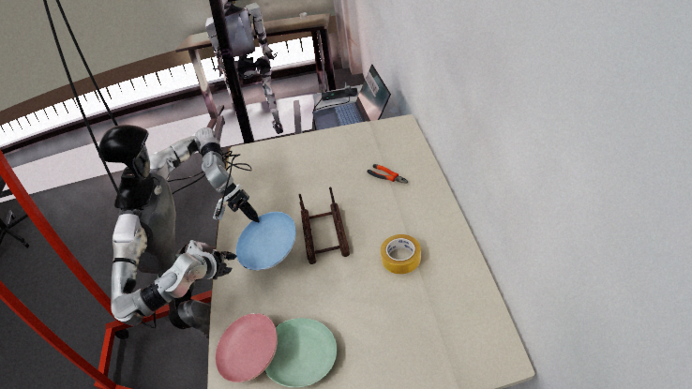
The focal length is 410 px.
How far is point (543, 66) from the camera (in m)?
0.639
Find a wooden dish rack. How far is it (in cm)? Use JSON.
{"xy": [345, 249], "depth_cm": 117.0}
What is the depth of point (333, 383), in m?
0.883
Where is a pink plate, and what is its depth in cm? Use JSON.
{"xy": [245, 340], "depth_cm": 96.4}
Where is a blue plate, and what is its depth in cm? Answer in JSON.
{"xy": [263, 240], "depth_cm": 112.9}
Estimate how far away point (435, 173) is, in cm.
141.6
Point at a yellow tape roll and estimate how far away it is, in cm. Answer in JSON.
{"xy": [395, 266], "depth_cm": 109.1}
